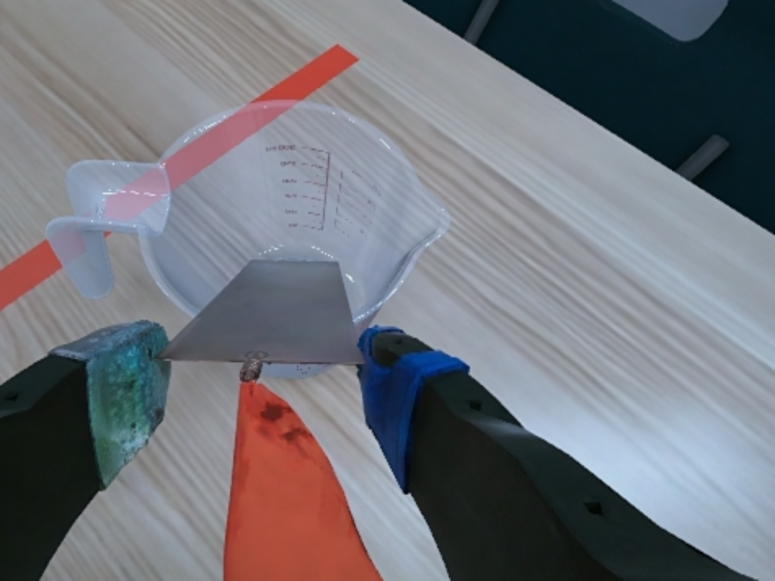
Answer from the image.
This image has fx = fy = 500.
Along the approach direction, how far is the clear empty measuring cup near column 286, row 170 past the fingertips?
1: 19.4 cm
2: 35.0 cm
3: 10.7 cm
3
